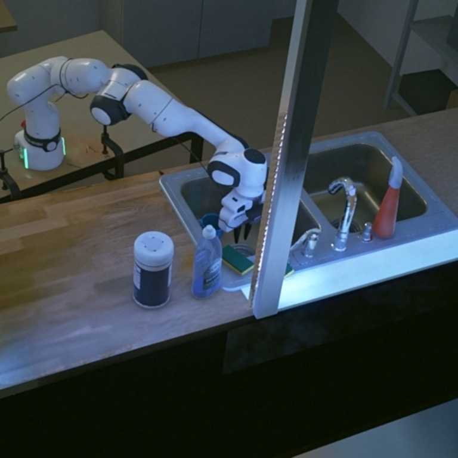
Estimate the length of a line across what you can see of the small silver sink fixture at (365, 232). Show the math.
Actual size ~ 6.3 cm
Endpoints: (365, 223), (365, 243)
Apparent size = 243 - 223 = 20 px
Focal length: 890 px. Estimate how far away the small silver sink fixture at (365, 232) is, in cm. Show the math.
Depth = focal length * actual size / apparent size = 890 * 6.3 / 20 = 280.4 cm
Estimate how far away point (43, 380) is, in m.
2.307
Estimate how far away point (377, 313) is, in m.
2.922
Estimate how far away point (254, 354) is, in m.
2.749
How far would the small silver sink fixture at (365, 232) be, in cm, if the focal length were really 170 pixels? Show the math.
Depth = focal length * actual size / apparent size = 170 * 6.3 / 20 = 53.5 cm
